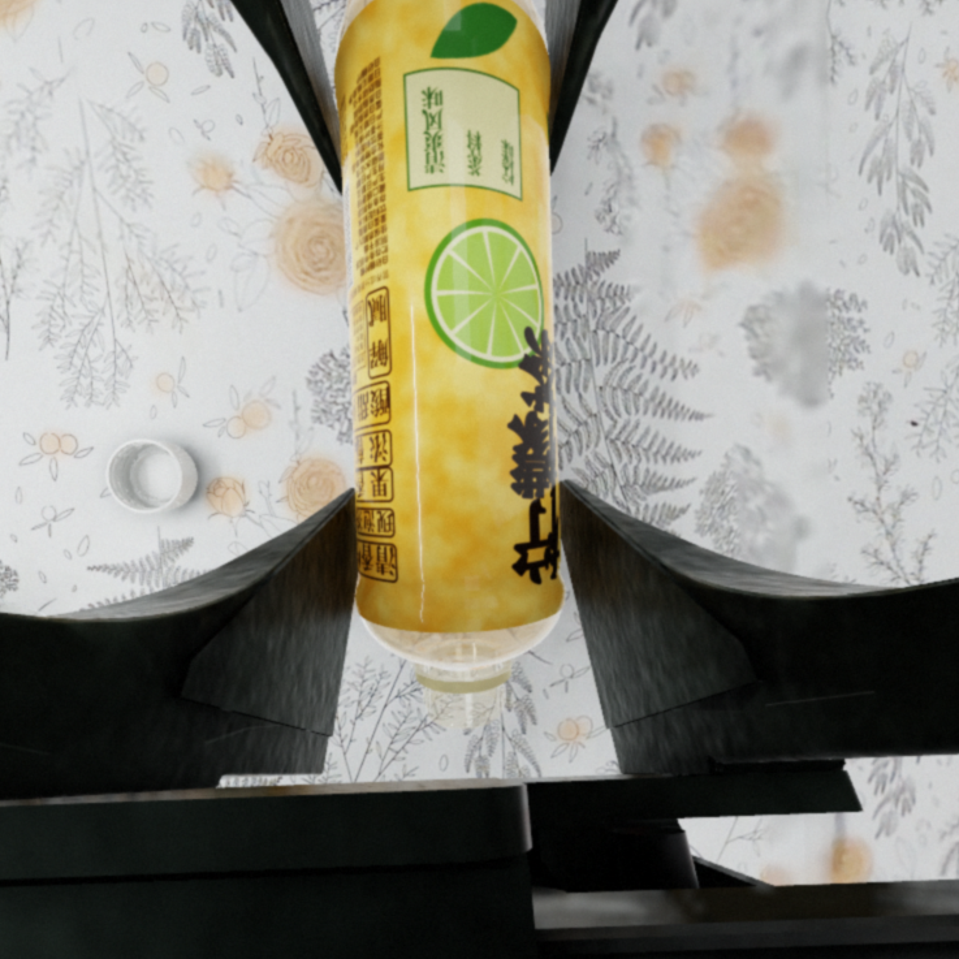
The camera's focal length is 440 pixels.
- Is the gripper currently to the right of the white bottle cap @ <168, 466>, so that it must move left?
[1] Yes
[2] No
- 1
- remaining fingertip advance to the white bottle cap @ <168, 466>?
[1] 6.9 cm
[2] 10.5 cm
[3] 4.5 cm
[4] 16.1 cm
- 3
